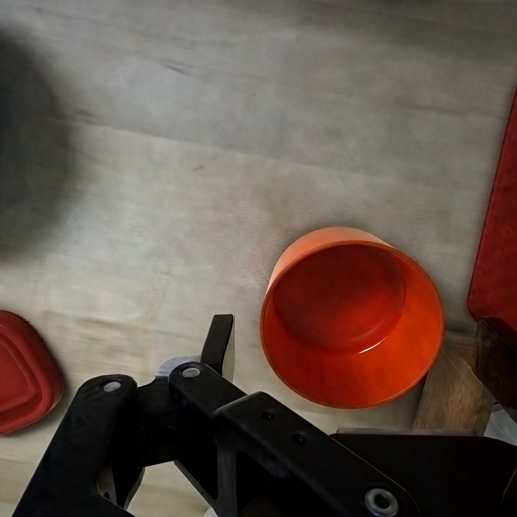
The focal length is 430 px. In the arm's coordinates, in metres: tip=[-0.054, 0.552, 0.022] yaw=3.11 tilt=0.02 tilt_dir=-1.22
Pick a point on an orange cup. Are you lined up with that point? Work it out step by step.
Orange cup: pixel (332, 310)
Spot straight below the gripper: (331, 287)
Offset right in the image: about 0.001 m
Offset up in the image: about -0.012 m
Image right, in the arm's axes = (cos(yaw), sin(yaw)) = (cos(3.11), sin(3.11)) = (-1.000, 0.032)
Image up, in the arm's axes = (-sin(yaw), cos(yaw)) = (-0.032, -1.000)
Move = offset right * image right + offset up * image up = 0.001 * (-1.000, 0.032) + (-0.012) * (-0.032, -1.000) = (-0.001, 0.012) m
Goal = tip + move = (-0.054, 0.552) + (-0.001, 0.012) = (-0.055, 0.564) m
Distance to move = sqrt((-0.001)^2 + 0.012^2) = 0.012 m
Lined up (within 0.02 m)? 0.012 < 0.02, so yes
